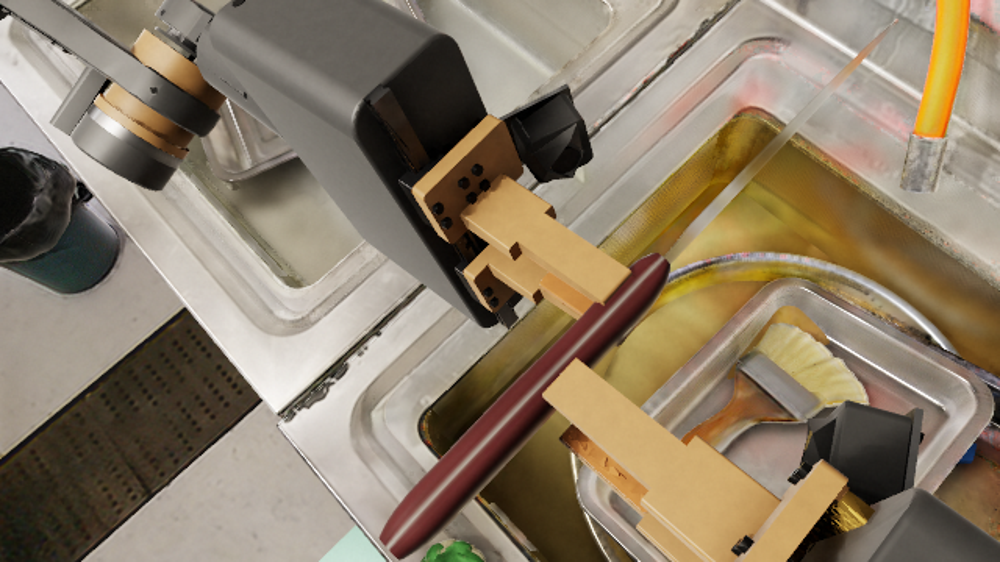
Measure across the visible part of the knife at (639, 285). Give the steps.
True span ≈ 23.0 cm
Edges: (389, 550), (879, 32)
Span in pixels = √((879 − 389)² + (550 − 32)²) = 713 px
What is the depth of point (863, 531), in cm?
14.2
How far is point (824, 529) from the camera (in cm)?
16.5
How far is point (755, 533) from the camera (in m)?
0.16
